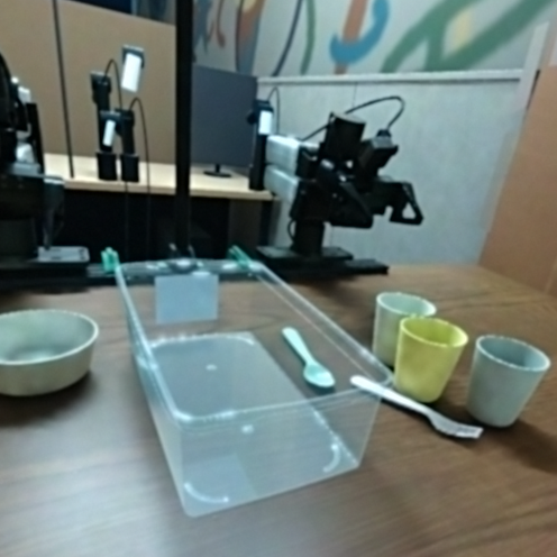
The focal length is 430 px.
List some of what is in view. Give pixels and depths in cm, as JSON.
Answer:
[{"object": "clear plastic container", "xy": [285, 379], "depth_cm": 49.9}, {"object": "yellow cup", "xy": [423, 366], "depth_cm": 45.6}, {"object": "blue-grey cup", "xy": [500, 377], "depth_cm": 42.2}]

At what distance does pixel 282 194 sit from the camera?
948mm

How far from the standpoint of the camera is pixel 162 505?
31.4cm

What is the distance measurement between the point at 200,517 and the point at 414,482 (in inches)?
7.52

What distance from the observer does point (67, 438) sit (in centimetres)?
37.7

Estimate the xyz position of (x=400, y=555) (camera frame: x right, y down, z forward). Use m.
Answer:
(0.093, 0.209, 0.285)

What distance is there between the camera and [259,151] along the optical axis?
1022 millimetres

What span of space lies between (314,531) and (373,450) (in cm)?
11.7

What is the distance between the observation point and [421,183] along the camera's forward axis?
1.38 metres

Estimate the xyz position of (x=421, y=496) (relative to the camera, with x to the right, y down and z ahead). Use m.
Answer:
(0.128, 0.195, 0.340)

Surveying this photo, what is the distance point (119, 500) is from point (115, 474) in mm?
29

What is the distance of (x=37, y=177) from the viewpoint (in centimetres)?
52.4

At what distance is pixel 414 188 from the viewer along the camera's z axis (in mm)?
1410

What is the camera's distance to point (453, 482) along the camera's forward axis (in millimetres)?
360
